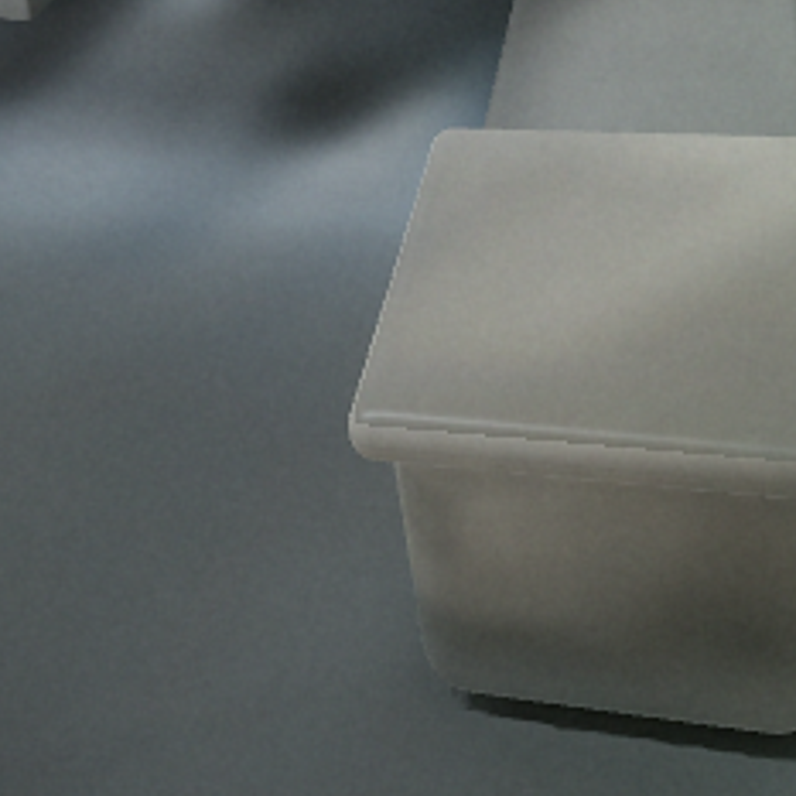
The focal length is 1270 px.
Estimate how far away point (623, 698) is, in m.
0.26
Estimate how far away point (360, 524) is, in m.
0.32
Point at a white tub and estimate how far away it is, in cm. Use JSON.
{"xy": [626, 357], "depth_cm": 22.1}
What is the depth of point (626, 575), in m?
0.23
